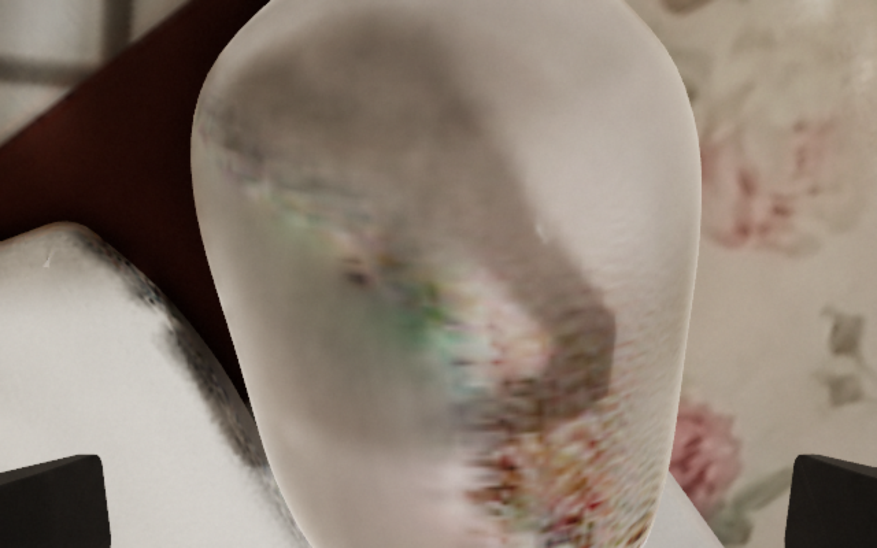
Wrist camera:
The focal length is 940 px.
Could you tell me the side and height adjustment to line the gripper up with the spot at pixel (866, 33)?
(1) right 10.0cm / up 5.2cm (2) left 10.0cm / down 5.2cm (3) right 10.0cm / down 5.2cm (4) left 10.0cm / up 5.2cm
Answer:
(1) right 10.0cm / up 5.2cm
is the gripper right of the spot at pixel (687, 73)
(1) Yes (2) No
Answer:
(2) No
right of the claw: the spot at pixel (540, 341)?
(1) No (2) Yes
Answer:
(2) Yes
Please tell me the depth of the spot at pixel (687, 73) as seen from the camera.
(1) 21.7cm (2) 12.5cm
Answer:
(1) 21.7cm
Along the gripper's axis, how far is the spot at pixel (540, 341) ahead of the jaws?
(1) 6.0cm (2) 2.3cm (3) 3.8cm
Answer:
(2) 2.3cm
